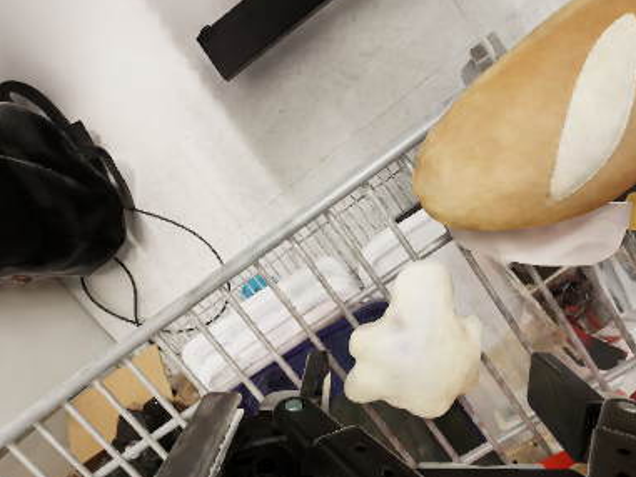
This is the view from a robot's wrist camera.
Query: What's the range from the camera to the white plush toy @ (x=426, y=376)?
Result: 15.8 centimetres
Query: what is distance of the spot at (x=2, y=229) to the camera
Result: 65.6 centimetres
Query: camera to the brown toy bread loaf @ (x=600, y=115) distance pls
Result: 11.9 centimetres
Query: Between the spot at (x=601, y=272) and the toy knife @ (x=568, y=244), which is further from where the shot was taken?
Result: the spot at (x=601, y=272)
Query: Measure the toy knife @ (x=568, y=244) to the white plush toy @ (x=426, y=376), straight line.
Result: 8.4 centimetres
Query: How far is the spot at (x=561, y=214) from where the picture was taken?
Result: 13.9 centimetres
